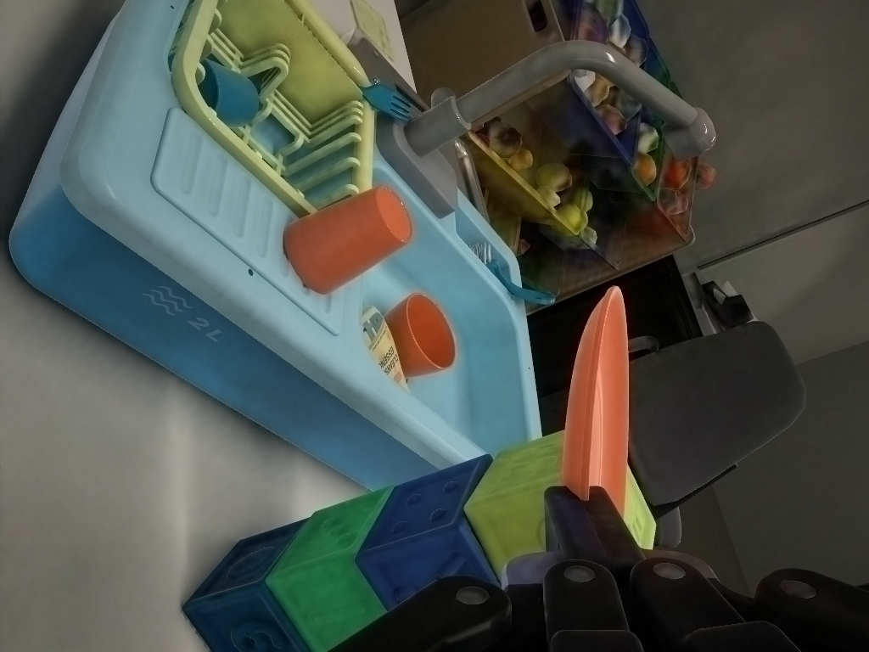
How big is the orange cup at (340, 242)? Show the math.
Actual size ≈ 6.3 cm
Edges: (292, 267), (407, 209)
Size in pixels = √((407 - 292)² + (267 - 209)²) = 129 px
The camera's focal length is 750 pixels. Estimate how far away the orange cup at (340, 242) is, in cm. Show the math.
Depth = focal length · actual size / size in pixels = 750 · 6.3 / 129 = 36.6 cm
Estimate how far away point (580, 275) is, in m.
2.076
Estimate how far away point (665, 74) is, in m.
1.702
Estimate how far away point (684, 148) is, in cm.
52.1
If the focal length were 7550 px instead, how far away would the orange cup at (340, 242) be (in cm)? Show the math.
Depth = focal length · actual size / size in pixels = 7550 · 6.3 / 129 = 368.7 cm
